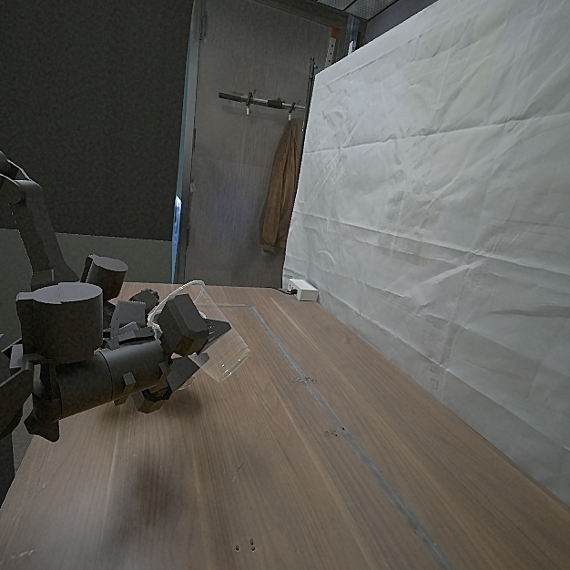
Say which is more distant from the camera: point (x=558, y=525) or the white power socket box located at (x=302, y=294).
Answer:
white power socket box located at (x=302, y=294)
Depth estimate for point (x=343, y=387), please. (Unit: cm) Just the number.
Answer:
74.5
Judging from the image, how far is the white power socket box located at (x=302, y=294) from point (x=310, y=505), in cm? Just the number.
Answer:
86.0
What is the distance between the camera and point (x=565, y=48), in cm? Just the number.
Answer:
54.3
